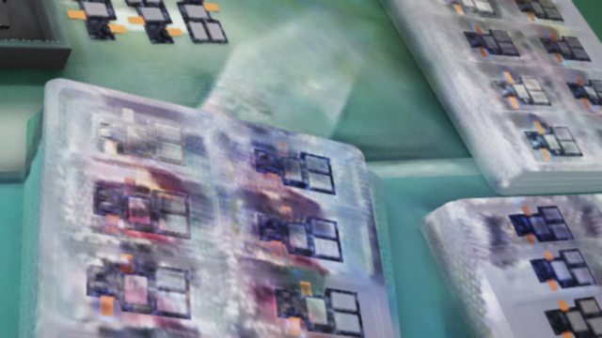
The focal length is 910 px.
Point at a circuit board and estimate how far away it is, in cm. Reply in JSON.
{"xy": [161, 300], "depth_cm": 79.9}
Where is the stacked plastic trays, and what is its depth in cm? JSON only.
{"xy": [442, 228], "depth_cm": 105.5}
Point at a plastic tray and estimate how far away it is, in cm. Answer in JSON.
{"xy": [465, 60], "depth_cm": 125.0}
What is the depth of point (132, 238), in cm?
82.5
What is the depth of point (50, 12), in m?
0.952
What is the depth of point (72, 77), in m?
0.962
